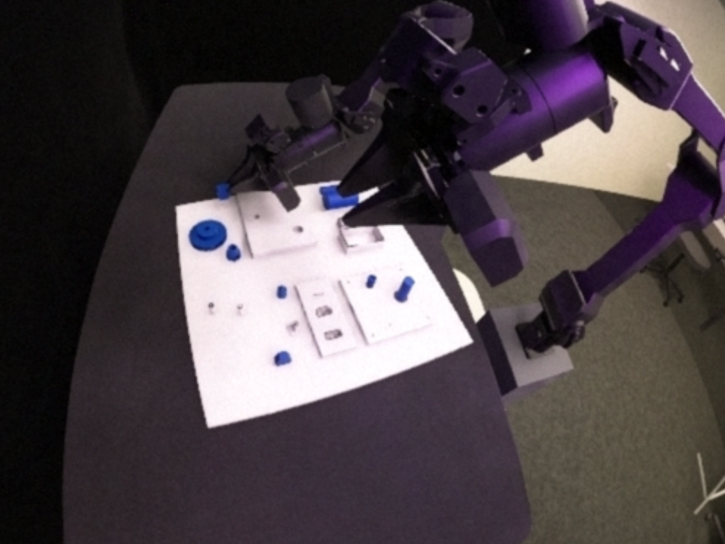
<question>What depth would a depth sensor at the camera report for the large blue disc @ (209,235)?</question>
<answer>48.1 cm</answer>
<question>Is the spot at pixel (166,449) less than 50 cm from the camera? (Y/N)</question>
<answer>Y</answer>
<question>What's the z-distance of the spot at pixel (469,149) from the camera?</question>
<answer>18.6 cm</answer>
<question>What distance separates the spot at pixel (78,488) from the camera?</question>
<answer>24.4 cm</answer>
